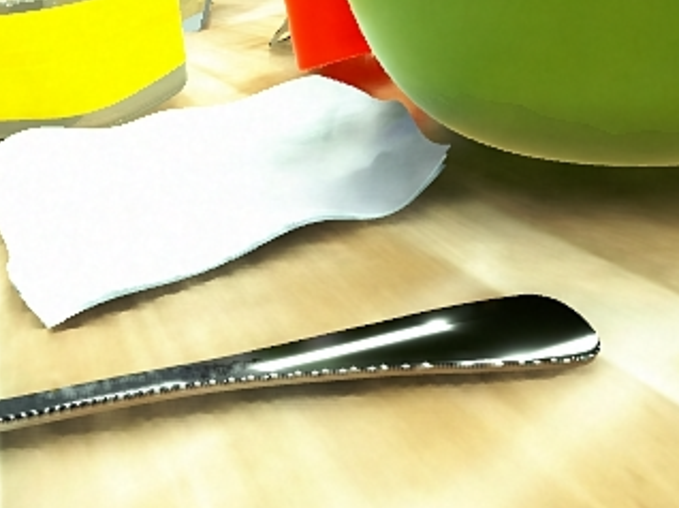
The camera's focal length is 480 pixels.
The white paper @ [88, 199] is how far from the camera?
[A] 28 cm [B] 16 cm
B
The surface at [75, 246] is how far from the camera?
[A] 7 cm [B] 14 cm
B
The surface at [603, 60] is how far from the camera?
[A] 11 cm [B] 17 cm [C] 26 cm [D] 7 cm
A
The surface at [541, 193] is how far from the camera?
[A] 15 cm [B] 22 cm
A
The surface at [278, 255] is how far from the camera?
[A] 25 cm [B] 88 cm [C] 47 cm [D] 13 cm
D
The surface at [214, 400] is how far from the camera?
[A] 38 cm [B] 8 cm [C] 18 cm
B
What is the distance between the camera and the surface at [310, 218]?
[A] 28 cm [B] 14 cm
B
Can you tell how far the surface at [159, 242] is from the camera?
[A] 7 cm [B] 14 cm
B
